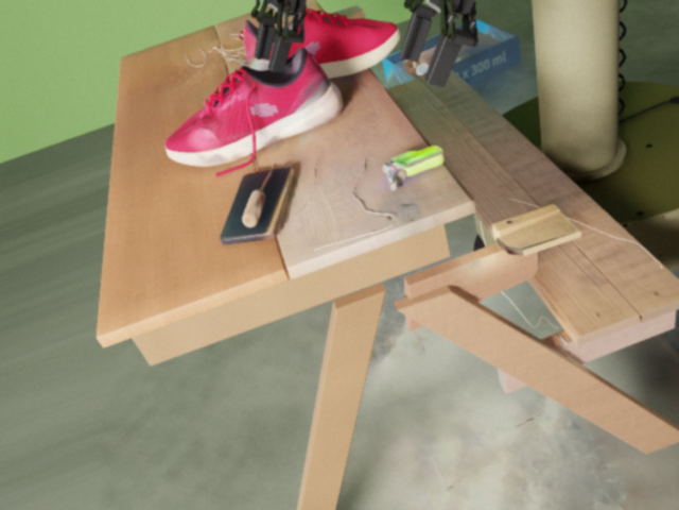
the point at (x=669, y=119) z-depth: 148 cm
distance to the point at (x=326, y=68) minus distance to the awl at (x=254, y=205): 31 cm
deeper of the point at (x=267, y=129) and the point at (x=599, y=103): the point at (x=599, y=103)
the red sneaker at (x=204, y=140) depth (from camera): 102 cm
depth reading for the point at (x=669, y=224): 127 cm
